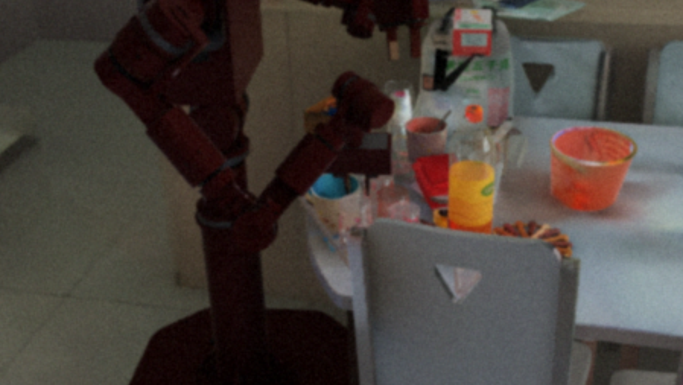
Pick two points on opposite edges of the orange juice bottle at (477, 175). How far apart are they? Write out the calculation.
Physical span ≈ 8.4 cm
Opposite edges: (448, 175), (494, 176)
Span in the image = √((494 - 448)² + (176 - 175)²) = 46 px
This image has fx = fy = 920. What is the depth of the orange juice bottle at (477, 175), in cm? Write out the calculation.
Distance from the camera = focal length × physical span / span in the image = 920 × 8.4 / 46 = 168.0 cm
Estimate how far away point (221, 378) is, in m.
2.224
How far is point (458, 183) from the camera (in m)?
1.715
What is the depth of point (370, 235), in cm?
152.0
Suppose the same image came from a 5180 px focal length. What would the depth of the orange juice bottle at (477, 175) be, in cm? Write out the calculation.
Distance from the camera = focal length × physical span / span in the image = 5180 × 8.4 / 46 = 945.9 cm
